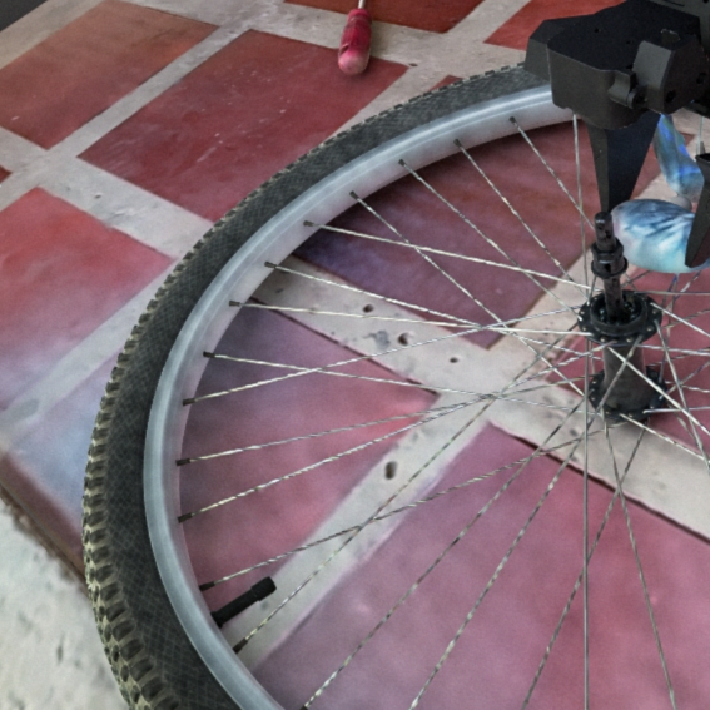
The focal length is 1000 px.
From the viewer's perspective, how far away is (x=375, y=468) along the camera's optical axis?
0.62 metres

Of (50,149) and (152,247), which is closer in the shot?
(152,247)

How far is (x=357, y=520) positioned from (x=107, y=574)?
0.496 feet

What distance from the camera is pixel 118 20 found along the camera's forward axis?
3.930 feet

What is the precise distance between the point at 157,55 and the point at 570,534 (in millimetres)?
773

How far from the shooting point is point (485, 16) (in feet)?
3.13

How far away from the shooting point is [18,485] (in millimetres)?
695

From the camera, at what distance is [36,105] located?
109.9cm

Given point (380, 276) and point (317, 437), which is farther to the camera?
point (380, 276)

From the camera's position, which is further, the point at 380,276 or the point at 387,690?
the point at 380,276

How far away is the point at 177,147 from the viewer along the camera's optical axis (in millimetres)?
950

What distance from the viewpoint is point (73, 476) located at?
68.7 centimetres

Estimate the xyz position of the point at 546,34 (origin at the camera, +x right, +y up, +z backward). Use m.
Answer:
(0.104, 0.175, -0.543)

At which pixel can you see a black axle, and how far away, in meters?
(605,251), 0.519 meters

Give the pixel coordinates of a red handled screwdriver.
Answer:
(362, 38)

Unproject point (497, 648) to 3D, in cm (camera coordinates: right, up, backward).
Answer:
(7.1, -14.7, -52.5)

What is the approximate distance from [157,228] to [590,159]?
36.7cm

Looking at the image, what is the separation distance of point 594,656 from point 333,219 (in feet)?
1.35

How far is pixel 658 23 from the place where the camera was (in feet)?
1.50
